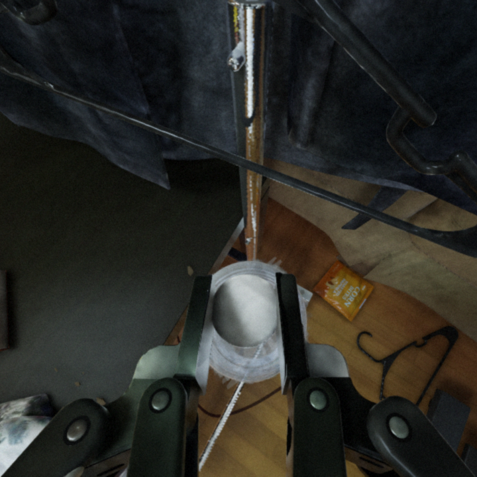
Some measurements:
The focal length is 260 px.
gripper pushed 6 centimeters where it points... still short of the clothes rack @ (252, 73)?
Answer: Yes.
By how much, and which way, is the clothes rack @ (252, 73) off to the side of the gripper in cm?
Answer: 0.2 centimeters right.
